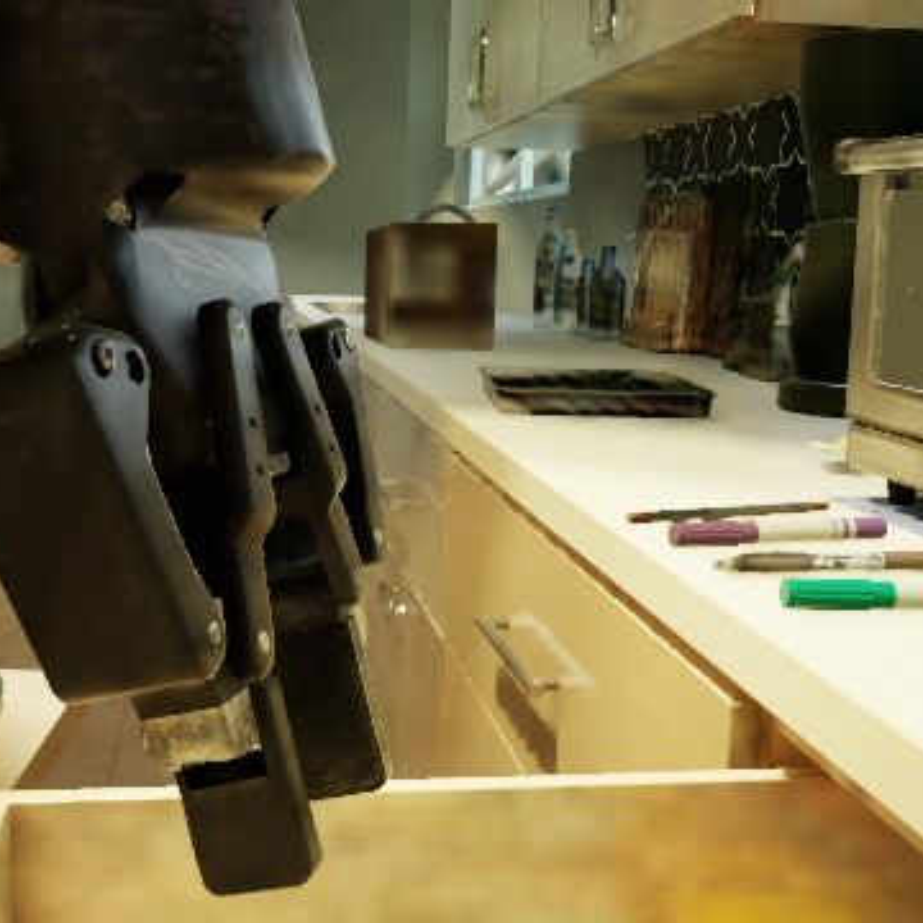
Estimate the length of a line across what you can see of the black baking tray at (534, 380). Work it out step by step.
Physical size ~ 26.8 cm
Opposite edges: (484, 390), (717, 395)
Apparent size = sqrt((717 - 484)**2 + (395 - 390)**2) = 233 px
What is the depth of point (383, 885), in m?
0.59
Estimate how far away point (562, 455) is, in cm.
113.4
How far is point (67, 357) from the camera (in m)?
0.19
